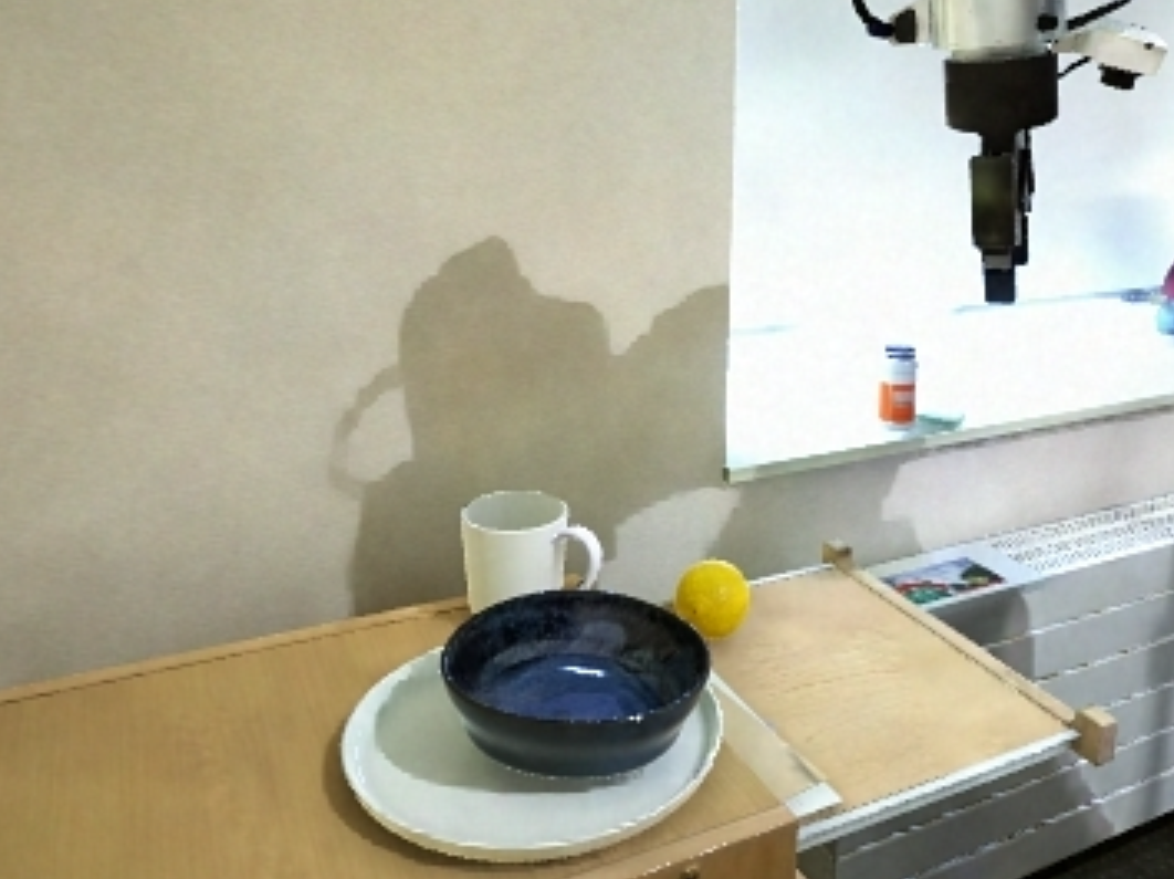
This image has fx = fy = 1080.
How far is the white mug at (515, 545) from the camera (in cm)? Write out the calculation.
True span ≈ 10.7 cm
Opposite edges: (464, 557), (586, 530)
Span in pixels = √((586 − 464)² + (557 − 530)²) = 125 px
Depth = focal length × true span ÷ span in pixels = 1080 × 10.7 ÷ 125 = 92.4 cm
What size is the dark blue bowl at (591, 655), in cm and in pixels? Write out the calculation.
True span ≈ 17.3 cm
Opposite edges: (445, 683), (705, 683)
Span in pixels = 705 − 445 = 260 px
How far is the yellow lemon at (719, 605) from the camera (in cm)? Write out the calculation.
True span ≈ 6.7 cm
Opposite edges: (686, 572), (739, 625)
Span in pixels = √((739 − 686)² + (625 − 572)²) = 75 px
Depth = focal length × true span ÷ span in pixels = 1080 × 6.7 ÷ 75 = 96.5 cm
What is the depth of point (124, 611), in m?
0.944
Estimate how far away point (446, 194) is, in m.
1.007
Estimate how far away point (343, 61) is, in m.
0.940
